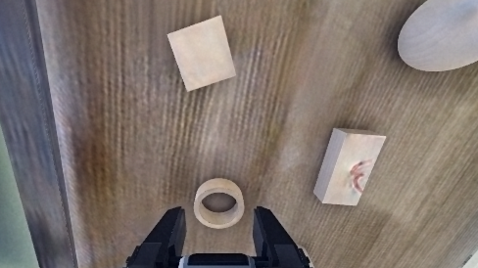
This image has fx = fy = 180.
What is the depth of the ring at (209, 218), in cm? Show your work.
Actual size ~ 4.4 cm
Edge pixels: (218, 178), (218, 228)
Size in pixels = 228 - 178 = 50 px
Depth = focal length * actual size / size in pixels = 180 * 4.4 / 50 = 15.8 cm
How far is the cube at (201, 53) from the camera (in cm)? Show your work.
Actual size ~ 2.9 cm
Edge pixels: (176, 62), (229, 45)
Size in pixels = sqrt((229 - 176)**2 + (62 - 45)**2) = 56 px
Depth = focal length * actual size / size in pixels = 180 * 2.9 / 56 = 9.3 cm
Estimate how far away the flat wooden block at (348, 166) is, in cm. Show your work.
Actual size ~ 6.1 cm
Edge pixels: (336, 204), (360, 130)
Size in pixels = sqrt((360 - 336)**2 + (204 - 130)**2) = 78 px
Depth = focal length * actual size / size in pixels = 180 * 6.1 / 78 = 14.1 cm
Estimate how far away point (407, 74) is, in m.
0.128
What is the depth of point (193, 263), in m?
0.064
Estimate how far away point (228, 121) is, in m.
0.138
